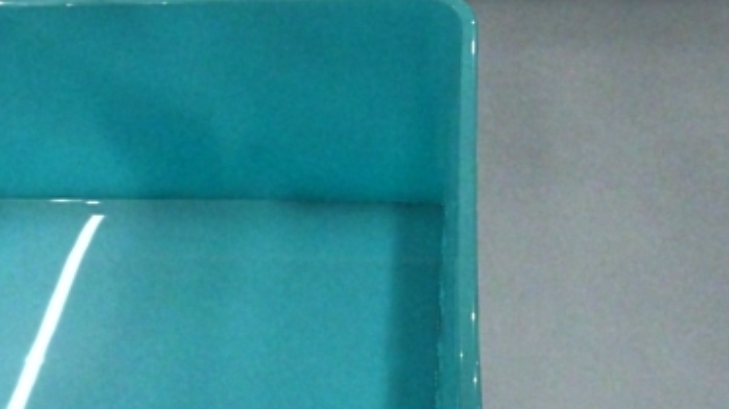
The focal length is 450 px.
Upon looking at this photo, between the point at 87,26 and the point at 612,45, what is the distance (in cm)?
28.8

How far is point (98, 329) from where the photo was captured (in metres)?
0.195

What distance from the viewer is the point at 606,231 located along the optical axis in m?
0.227

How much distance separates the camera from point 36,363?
0.637 feet

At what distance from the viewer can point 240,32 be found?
0.133 m

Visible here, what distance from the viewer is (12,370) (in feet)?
0.639

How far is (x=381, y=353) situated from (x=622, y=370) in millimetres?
127

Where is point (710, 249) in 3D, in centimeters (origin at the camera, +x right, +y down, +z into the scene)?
(19.2, 2.5, 20.9)

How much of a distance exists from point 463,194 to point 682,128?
0.244 m

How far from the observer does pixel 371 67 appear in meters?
0.134

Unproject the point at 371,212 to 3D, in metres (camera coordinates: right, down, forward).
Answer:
(0.007, 0.004, 0.193)

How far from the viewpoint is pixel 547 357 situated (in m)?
0.206

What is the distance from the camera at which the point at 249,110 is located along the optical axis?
6.26 inches

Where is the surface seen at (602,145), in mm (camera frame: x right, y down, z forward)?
(150, -35, 252)

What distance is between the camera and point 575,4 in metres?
0.306

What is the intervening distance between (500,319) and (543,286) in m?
0.030

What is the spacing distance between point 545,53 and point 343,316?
230mm
